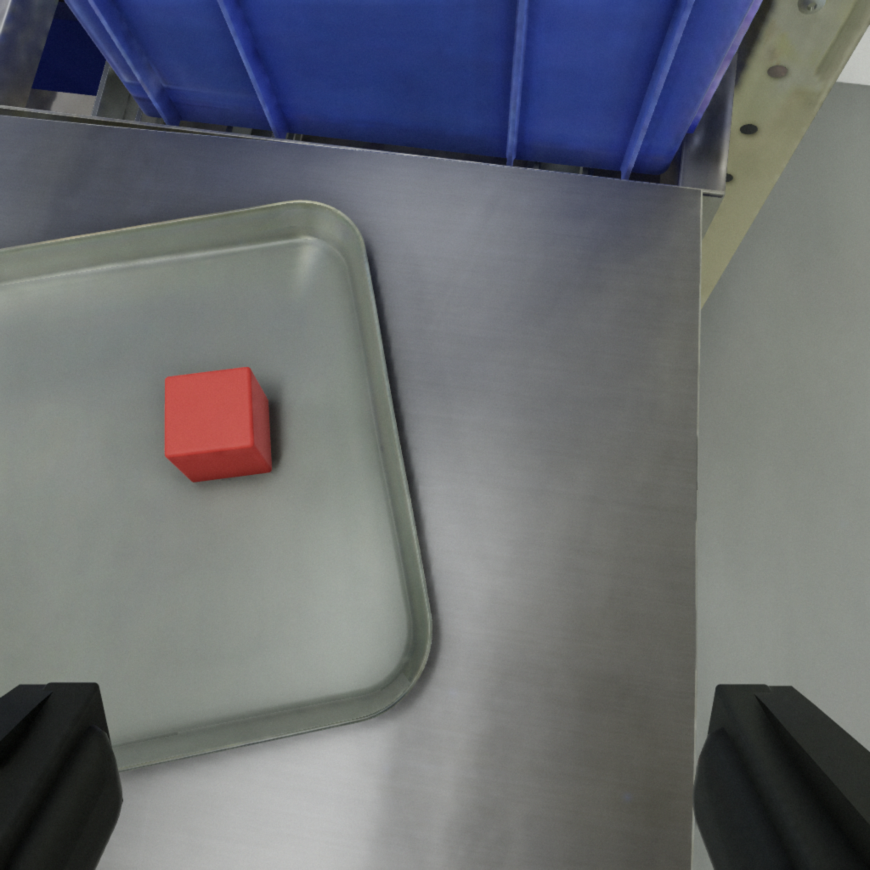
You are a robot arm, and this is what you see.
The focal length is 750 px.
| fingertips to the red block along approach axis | 0.221 m |
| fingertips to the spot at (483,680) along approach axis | 0.172 m |
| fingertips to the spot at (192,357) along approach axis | 0.276 m |
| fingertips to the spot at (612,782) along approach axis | 0.145 m |
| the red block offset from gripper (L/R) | 0.090 m to the left |
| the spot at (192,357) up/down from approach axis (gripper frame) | 0.026 m down |
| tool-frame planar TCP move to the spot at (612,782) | 0.074 m to the right, 0.162 m down |
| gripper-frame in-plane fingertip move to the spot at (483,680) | 0.024 m to the right, 0.135 m down |
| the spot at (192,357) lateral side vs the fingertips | Left |
